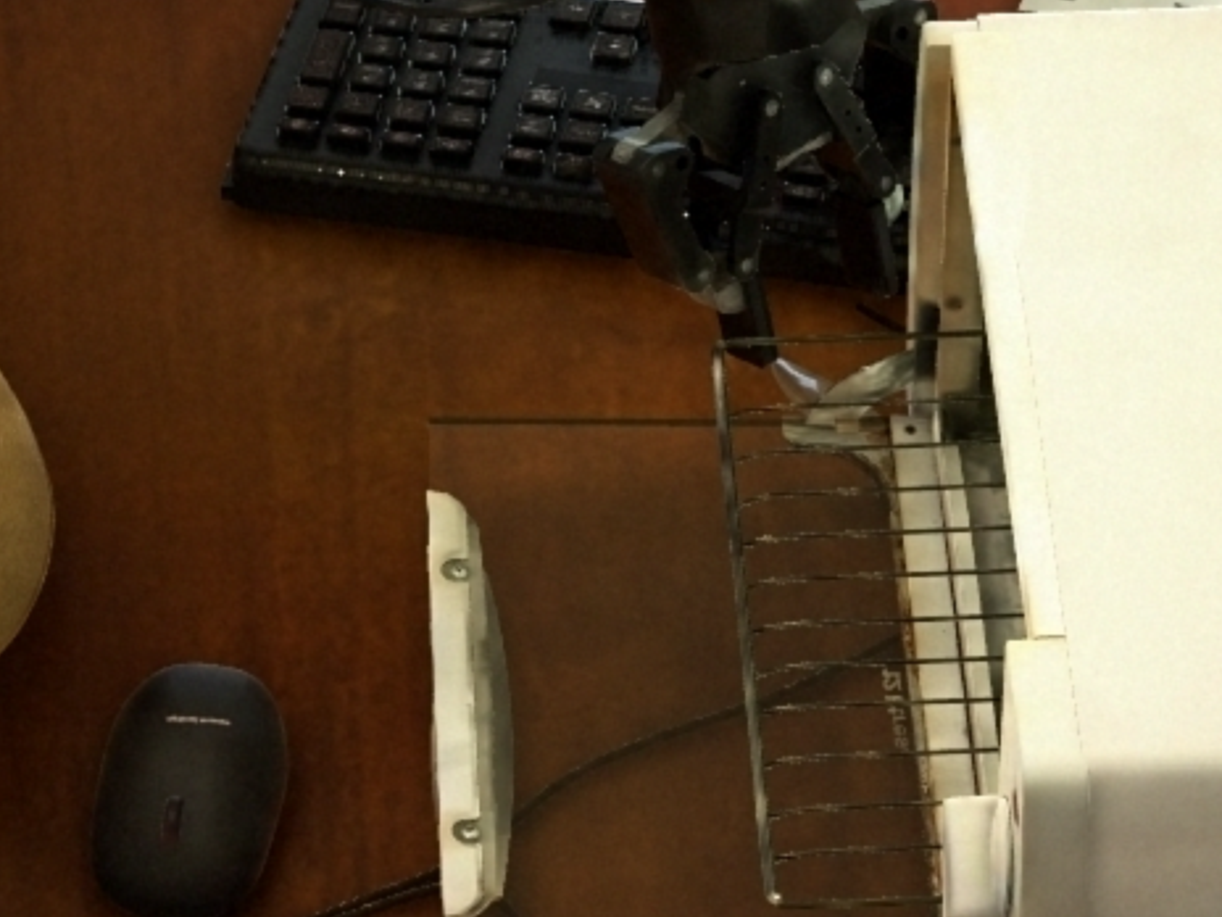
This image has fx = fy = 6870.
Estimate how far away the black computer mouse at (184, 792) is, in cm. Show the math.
Physical size ~ 6.0 cm
Edges: (100, 771), (278, 816)
Size in the image = sqrt((278 - 100)**2 + (816 - 771)**2) = 184 px
Depth = focal length * physical size / size in the image = 6870 * 6.0 / 184 = 224.0 cm
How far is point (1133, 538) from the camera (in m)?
2.103
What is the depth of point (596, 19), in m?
2.570
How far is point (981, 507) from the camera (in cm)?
236.5
